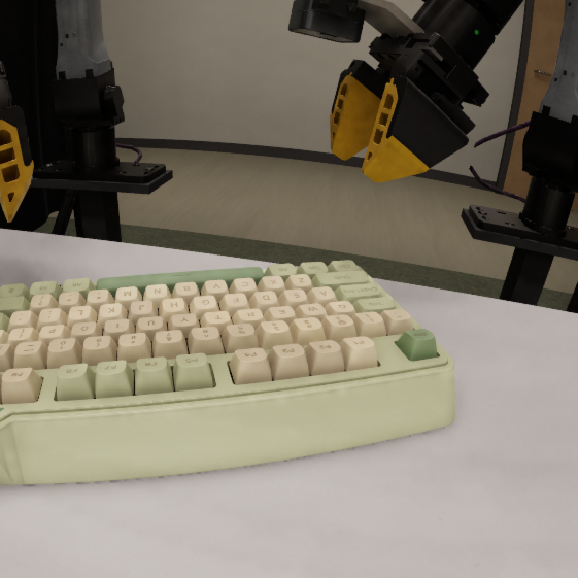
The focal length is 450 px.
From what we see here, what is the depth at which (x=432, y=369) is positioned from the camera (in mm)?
228

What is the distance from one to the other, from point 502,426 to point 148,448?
0.639 feet

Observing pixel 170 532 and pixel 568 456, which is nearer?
pixel 170 532

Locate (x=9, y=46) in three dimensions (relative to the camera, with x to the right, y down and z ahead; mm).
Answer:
(-911, -824, 1130)

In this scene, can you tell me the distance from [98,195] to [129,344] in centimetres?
44.5

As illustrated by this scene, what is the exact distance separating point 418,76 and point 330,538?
0.835 ft

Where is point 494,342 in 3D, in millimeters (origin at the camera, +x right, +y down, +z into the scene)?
(153, 39, 307)

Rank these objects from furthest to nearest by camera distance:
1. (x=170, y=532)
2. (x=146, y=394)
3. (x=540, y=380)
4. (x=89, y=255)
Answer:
(x=89, y=255) → (x=540, y=380) → (x=146, y=394) → (x=170, y=532)

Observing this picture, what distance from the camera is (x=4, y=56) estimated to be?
3.687 ft

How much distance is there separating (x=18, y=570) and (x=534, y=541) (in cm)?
22.9

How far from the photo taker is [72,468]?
17.5 cm

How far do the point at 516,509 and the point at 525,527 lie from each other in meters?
0.011

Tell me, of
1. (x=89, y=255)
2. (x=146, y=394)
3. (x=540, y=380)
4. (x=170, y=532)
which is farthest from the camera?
(x=89, y=255)

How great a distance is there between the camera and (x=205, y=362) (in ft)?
0.658

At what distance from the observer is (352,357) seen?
0.725 ft

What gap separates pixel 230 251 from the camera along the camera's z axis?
186.8 cm

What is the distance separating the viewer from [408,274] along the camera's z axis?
5.995ft

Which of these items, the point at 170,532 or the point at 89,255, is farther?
the point at 89,255

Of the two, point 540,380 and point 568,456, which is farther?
point 540,380

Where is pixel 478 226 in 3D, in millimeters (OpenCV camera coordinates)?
(233, -78, 511)

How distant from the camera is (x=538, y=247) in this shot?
1.634 ft

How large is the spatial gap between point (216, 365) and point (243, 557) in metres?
0.095

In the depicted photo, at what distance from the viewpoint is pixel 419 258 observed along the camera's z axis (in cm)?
200.0
